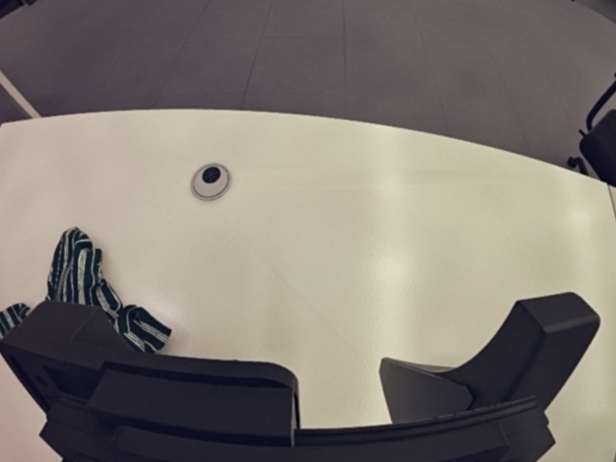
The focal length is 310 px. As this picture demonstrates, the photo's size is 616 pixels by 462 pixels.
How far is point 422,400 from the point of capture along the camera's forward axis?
9.3cm

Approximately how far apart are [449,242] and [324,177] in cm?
18.7

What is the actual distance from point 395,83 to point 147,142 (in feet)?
4.604

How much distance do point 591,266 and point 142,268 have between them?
0.676 meters

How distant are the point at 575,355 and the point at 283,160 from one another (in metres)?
0.407

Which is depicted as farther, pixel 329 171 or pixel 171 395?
pixel 329 171

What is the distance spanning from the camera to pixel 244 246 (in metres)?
0.379

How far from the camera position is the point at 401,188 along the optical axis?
406 millimetres

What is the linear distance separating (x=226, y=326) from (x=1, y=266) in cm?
45.5

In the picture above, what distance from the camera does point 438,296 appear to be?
1.162 ft

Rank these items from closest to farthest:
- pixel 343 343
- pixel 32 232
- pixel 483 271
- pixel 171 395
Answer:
pixel 171 395
pixel 343 343
pixel 483 271
pixel 32 232

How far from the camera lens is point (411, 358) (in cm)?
32.9

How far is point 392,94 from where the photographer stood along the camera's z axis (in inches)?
56.63

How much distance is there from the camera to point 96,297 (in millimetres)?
334

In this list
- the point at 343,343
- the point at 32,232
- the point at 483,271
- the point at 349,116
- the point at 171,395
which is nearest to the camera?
the point at 171,395

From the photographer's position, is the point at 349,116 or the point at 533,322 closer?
the point at 533,322

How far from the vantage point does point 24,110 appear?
1116 mm

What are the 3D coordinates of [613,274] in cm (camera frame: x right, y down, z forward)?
(52.8, 7.4, 35.4)

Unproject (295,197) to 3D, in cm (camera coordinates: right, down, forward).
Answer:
(-1.6, -4.3, 40.2)

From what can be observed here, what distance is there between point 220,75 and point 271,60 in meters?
0.291

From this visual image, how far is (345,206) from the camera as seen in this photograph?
0.397m

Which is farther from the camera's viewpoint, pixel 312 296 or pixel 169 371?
pixel 312 296

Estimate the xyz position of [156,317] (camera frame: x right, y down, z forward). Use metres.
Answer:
(-0.187, 0.107, 0.346)
